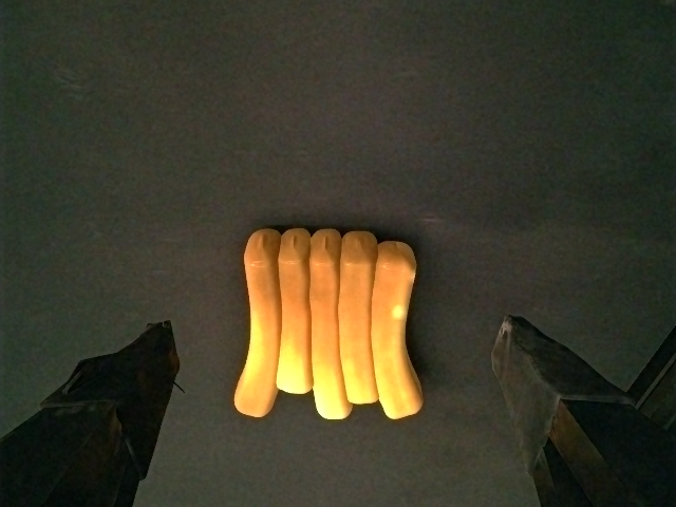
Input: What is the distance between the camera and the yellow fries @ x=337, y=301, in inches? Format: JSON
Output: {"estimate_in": 6.0}
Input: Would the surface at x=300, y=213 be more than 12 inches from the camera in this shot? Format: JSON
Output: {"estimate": false}
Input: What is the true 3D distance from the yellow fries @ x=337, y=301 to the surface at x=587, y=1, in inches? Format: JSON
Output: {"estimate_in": 3.4}
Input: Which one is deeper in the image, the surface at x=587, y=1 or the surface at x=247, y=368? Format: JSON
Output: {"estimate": "surface at x=247, y=368"}
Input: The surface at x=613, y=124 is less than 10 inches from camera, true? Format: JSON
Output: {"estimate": true}
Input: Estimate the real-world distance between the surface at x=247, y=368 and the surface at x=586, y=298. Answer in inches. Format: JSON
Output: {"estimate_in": 3.8}
